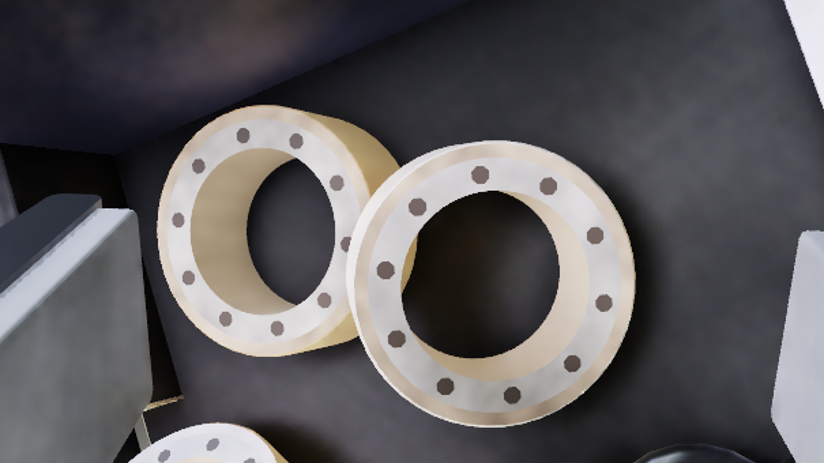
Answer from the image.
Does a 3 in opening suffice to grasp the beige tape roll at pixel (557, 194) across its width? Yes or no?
yes
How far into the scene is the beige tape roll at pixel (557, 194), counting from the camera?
5.7 in
